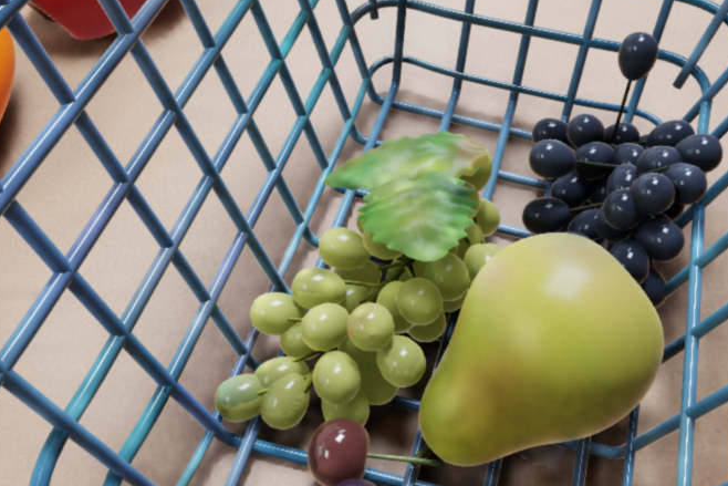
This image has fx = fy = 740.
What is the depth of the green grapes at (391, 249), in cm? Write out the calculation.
Real span ≈ 12.1 cm
Endpoints: (291, 427), (457, 134)
Span in pixels = √((457 - 291)² + (427 - 134)²) = 337 px
Depth = focal length · real span / span in pixels = 740 · 12.1 / 337 = 26.6 cm
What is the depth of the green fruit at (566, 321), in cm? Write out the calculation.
Real span ≈ 7.4 cm
Endpoints: (509, 454), (600, 246)
Span in pixels = √((600 - 509)² + (454 - 246)²) = 227 px
Depth = focal length · real span / span in pixels = 740 · 7.4 / 227 = 24.1 cm
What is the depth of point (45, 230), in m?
0.310
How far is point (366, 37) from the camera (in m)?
0.399
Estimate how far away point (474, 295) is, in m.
0.244
